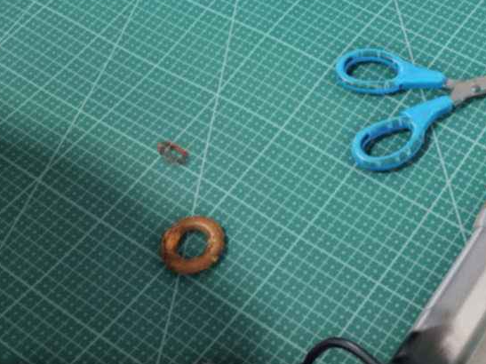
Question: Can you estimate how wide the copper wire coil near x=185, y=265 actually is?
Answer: 35 mm

